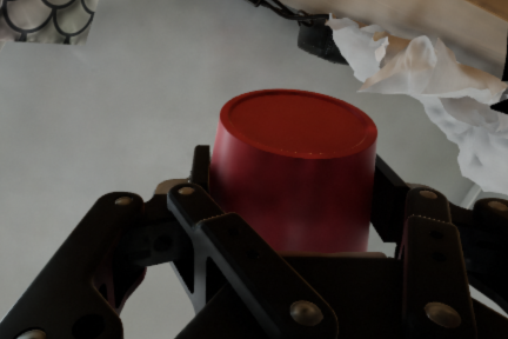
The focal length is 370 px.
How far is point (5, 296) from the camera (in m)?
0.689
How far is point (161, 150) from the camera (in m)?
0.638
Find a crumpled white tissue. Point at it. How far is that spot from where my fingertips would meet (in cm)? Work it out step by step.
Where the fingertips would meet: at (280, 162), depth ≈ 17.0 cm
Crumpled white tissue: at (409, 72), depth ≈ 16.6 cm
Ahead = object depth - fingertip depth = 16.6 - 17.0 = -0.4 cm
Right of the fingertips ≈ 5.7 cm
Down from the fingertips ≈ -4.0 cm
Total distance = √(ahead² + right² + down²) = √((-0.4)² + 5.7² + (-4.0)²) = 7.0 cm
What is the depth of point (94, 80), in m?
0.583
